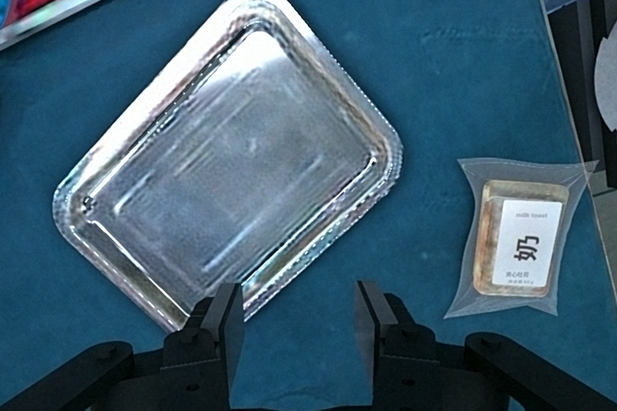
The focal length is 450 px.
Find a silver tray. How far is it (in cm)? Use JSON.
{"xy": [252, 203], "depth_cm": 39.2}
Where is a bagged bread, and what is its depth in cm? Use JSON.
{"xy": [526, 271], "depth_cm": 37.0}
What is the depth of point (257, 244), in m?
0.401
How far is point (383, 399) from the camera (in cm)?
8.0
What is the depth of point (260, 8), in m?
0.342
